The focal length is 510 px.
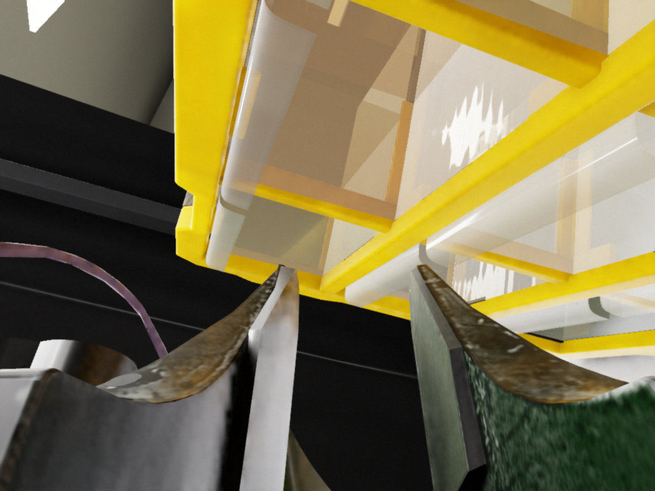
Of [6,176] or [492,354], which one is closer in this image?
[492,354]

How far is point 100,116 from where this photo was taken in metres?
1.380

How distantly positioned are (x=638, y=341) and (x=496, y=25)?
278mm

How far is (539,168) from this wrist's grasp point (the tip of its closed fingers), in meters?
0.061

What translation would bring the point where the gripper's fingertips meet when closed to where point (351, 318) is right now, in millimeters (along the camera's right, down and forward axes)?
(77, 246, 1630)

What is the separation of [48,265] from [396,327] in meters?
1.127

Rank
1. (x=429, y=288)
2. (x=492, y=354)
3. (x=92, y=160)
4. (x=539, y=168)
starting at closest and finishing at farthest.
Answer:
(x=492, y=354)
(x=429, y=288)
(x=539, y=168)
(x=92, y=160)

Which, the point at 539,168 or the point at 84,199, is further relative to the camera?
the point at 84,199

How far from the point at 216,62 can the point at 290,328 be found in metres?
0.071

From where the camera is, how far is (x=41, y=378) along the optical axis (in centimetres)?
3.5

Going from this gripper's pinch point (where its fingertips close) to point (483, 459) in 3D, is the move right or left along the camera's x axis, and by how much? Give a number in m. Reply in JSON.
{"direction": "right", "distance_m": 0.017}

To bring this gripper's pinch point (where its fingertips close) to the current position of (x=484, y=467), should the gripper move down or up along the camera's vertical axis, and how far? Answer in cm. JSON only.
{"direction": "down", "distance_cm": 3.0}

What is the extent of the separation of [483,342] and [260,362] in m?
0.040

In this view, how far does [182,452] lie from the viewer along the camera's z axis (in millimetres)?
61

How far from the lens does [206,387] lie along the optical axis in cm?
7.1

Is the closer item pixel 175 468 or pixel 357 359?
pixel 175 468

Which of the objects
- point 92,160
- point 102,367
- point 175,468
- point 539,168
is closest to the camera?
point 175,468

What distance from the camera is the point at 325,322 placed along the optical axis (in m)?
1.725

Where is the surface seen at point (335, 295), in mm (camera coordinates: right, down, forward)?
(5, 33, 345)

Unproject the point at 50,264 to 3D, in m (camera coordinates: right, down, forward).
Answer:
(-0.809, 0.055, 1.497)

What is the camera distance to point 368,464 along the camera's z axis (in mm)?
1409

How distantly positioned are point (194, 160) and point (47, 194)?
4.807 feet

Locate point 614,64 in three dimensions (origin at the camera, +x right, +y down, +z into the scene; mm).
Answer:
(63, -40, 113)

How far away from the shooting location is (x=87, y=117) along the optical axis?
139.0cm

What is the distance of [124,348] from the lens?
1389 millimetres

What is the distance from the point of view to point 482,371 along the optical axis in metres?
0.076

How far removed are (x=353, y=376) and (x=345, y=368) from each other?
34 millimetres
